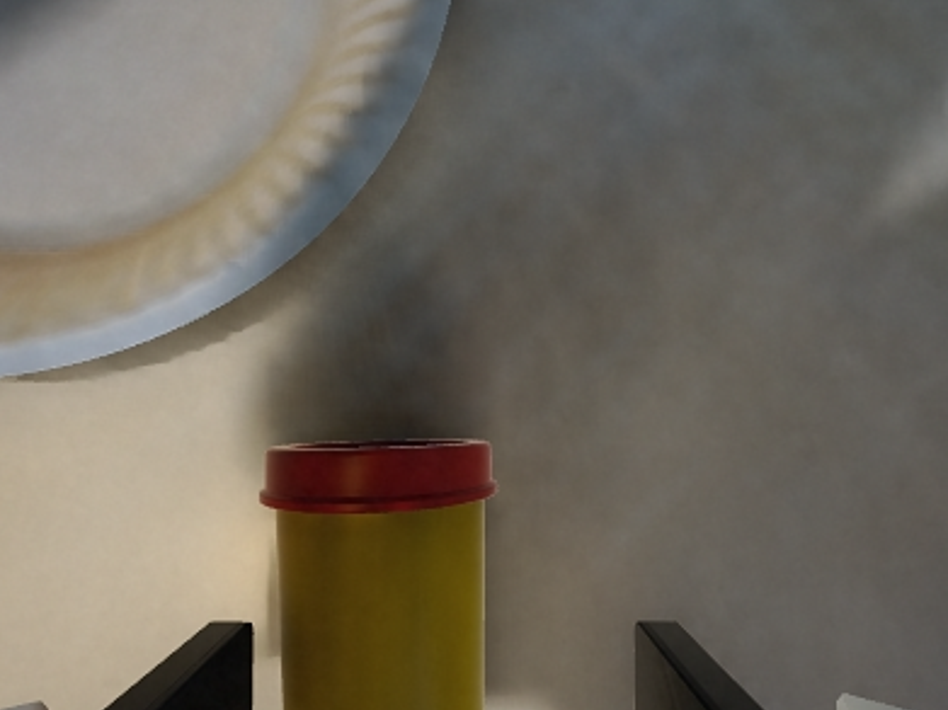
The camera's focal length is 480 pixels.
Question: sideways offset the spot at (66, 374) vs gripper
Answer: left 97 mm

Question: How far forward is the spot at (66, 374), measured from the fingertips along where the gripper points?
Answer: about 32 mm

Question: To point directly at the spot at (66, 374), which way does the arm need to shift in the wrist camera view, upward or downward?
Answer: up

